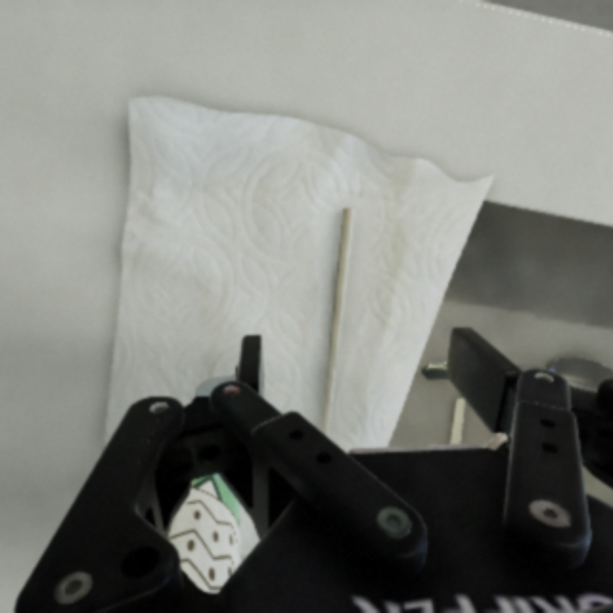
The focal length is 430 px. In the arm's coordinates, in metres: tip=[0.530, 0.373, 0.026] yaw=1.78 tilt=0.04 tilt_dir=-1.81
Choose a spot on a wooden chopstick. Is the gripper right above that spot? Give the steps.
Wooden chopstick: pixel (347, 232)
Where the gripper would land: (330, 289)
Gap right in the picture ≈ 0.008 m
Gap up in the picture ≈ 0.033 m
Picture right, in the arm's axes = (cos(yaw), sin(yaw)) = (cos(1.78), sin(1.78)) = (-0.208, 0.978)
Picture up, in the arm's axes = (-sin(yaw), cos(yaw)) = (-0.978, -0.208)
Move = gap right × picture right + gap up × picture up = 0.008 × (-0.208, 0.978) + 0.033 × (-0.978, -0.208) = (-0.034, 0.001) m
New position = tip + move = (0.530, 0.373) + (-0.034, 0.001) = (0.496, 0.374) m
Length of the move = √((-0.034)² + 0.001²) = 0.034 m
Lined up (within 0.02 m)? 0.034 ≥ 0.02, so no
